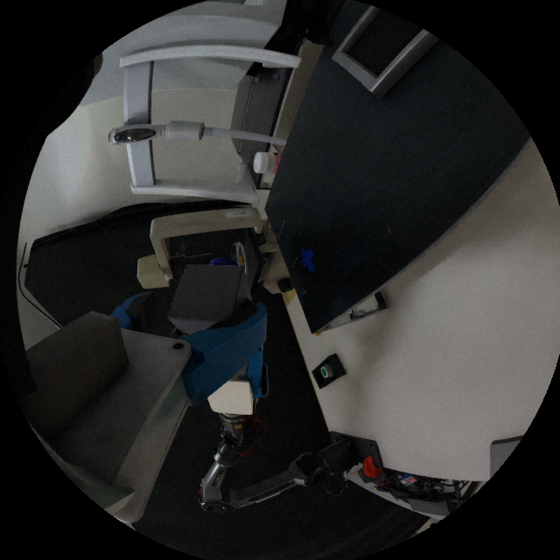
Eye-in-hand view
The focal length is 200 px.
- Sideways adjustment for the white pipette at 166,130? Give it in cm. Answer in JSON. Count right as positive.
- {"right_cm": -10.0}
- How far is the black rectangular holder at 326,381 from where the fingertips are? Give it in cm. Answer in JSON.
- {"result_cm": 44.7}
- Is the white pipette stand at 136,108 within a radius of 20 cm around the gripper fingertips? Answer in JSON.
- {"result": false}
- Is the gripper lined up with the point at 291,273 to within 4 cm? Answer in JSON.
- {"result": false}
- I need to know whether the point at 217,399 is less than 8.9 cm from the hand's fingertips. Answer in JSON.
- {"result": false}
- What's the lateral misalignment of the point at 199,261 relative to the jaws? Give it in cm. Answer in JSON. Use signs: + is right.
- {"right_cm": -13.0}
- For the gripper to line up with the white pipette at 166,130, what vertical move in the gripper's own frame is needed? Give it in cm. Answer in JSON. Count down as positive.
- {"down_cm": -23.4}
